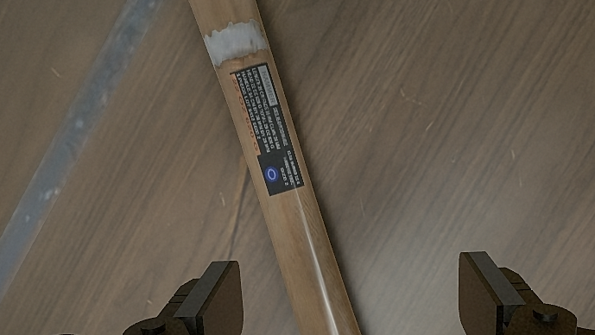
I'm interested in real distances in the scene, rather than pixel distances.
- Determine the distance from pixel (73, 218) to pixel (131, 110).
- 8.0 cm
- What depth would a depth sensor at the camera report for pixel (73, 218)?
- 35.3 cm
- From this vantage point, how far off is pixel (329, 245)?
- 30.8 cm
